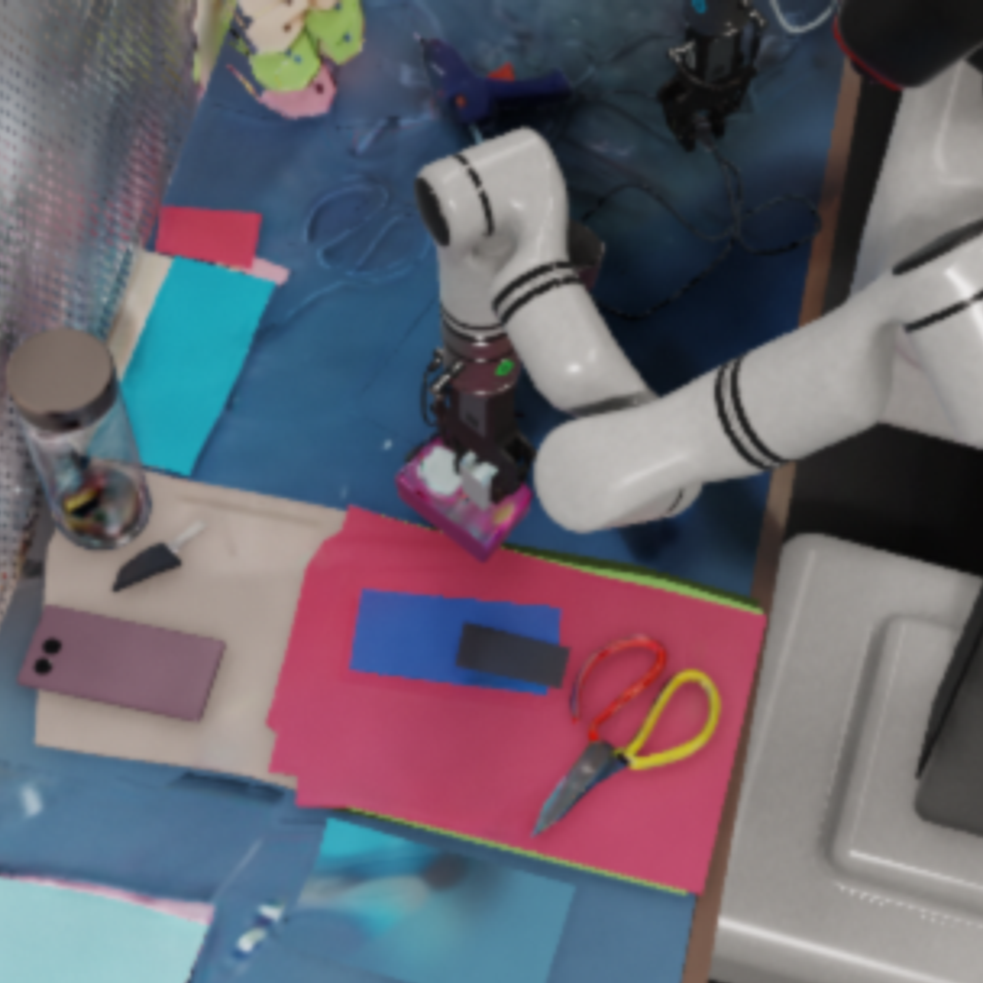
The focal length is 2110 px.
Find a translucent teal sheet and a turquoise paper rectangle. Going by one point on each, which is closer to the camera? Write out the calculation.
Translucent teal sheet: at (399, 897), depth ≈ 157.9 cm
Turquoise paper rectangle: at (198, 312), depth ≈ 181.3 cm
Depths: 157.9 < 181.3
Closer to the camera: translucent teal sheet
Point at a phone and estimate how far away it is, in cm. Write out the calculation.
Pixel: (140, 658)
Edge pixels: (29, 643), (213, 682)
Apparent size = √((213 - 29)² + (682 - 643)²) = 188 px
True size ≈ 14.6 cm
Distance from the camera = focal length · true size / apparent size = 2110 · 14.6 / 188 = 163.9 cm
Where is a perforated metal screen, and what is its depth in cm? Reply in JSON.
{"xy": [205, 30], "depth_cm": 190.3}
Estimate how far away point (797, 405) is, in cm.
121.6
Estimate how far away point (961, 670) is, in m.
1.886
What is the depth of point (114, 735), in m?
1.622
